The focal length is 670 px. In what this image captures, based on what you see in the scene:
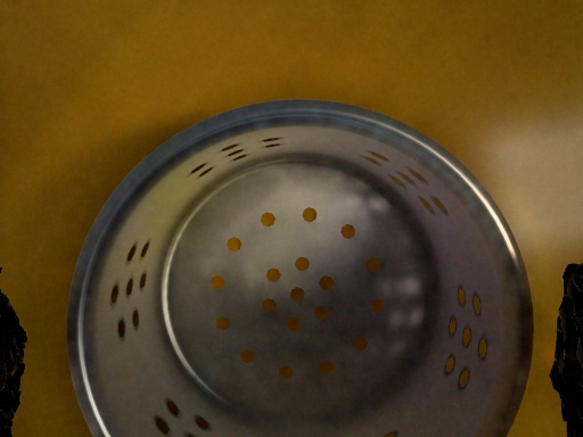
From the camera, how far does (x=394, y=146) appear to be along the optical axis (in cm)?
10.5

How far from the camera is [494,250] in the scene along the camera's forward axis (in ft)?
0.347

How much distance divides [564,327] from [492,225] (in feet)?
0.060

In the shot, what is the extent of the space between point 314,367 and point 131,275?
0.045 metres

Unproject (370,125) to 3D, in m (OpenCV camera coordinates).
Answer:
(0.012, -0.014, 0.103)

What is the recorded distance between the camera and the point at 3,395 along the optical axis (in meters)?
0.098

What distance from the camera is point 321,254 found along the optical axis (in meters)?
0.141

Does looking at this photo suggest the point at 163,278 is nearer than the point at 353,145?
No

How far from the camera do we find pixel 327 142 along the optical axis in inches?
4.77

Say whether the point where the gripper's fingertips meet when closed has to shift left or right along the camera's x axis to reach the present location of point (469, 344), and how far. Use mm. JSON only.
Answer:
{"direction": "right", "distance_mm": 34}

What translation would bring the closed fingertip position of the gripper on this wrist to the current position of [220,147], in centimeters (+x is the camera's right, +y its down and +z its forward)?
(-1.1, -2.5, 1.0)

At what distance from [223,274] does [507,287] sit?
60 mm

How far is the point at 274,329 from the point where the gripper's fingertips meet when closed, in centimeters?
4.3

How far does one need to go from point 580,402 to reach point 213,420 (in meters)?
0.073

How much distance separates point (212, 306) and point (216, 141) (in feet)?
0.157

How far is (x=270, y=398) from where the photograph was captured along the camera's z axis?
143 millimetres

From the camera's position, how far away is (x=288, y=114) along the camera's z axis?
0.103 meters

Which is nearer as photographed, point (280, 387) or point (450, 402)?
point (450, 402)

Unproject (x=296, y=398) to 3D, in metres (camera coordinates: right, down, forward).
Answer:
(0.001, 0.038, 0.143)

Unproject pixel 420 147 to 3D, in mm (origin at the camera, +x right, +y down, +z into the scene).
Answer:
(20, -11, 103)

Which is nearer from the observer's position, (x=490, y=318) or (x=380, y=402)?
(x=490, y=318)

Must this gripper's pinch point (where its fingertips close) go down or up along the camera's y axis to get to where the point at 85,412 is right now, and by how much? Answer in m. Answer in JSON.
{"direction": "down", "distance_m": 0.017}

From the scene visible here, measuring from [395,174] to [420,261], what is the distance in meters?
0.025

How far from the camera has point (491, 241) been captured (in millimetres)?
106

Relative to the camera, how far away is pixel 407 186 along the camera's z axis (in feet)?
0.418
